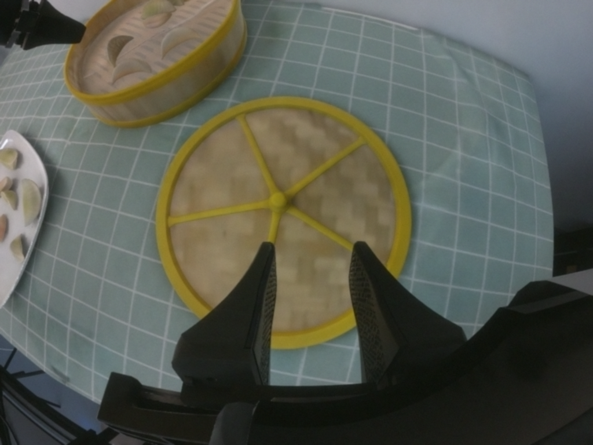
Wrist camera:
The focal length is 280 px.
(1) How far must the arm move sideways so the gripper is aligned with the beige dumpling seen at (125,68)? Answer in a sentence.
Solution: In the left-right direction, the beige dumpling seen at (125,68) is displaced from the claw by 21.9 centimeters left.
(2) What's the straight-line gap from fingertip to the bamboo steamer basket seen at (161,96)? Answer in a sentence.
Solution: From the fingertips, the distance to the bamboo steamer basket seen at (161,96) comes to 25.2 centimeters.
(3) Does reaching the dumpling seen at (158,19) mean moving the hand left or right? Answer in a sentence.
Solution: Aligning the TCP with the dumpling seen at (158,19) requires a shift to the left.
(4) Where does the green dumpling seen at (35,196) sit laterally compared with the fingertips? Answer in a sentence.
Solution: To line the gripper up with the green dumpling seen at (35,196), it needs to move 36.1 centimeters left.
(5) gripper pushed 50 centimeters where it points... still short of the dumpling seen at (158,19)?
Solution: No.
